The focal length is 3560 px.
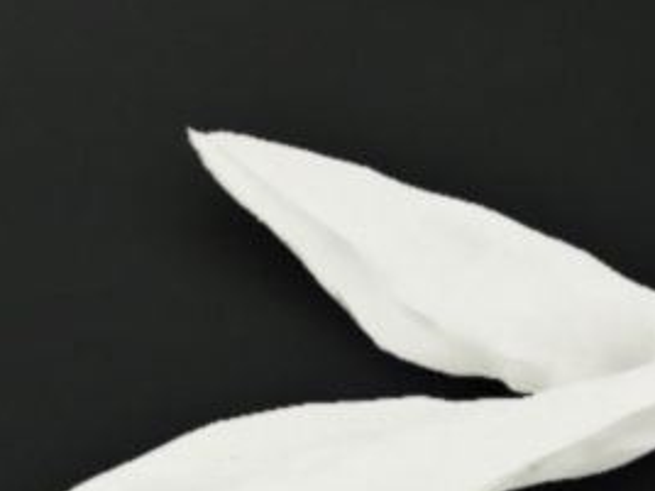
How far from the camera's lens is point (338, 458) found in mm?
273

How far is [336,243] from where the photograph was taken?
293mm

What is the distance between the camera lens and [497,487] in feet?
0.882

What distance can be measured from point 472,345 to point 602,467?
17 mm

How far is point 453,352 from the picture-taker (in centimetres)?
28.7

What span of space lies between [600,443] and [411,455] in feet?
0.046

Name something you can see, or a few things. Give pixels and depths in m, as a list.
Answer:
- white folded tissue (424, 262): 0.290 m

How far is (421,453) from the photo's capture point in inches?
10.60

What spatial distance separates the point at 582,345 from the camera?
282 mm

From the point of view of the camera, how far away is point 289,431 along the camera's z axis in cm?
27.8

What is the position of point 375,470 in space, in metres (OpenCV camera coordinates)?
(0.004, 0.017, 0.270)

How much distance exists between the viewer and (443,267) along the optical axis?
28.9 cm

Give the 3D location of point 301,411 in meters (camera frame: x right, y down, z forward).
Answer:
(-0.002, 0.013, 0.280)
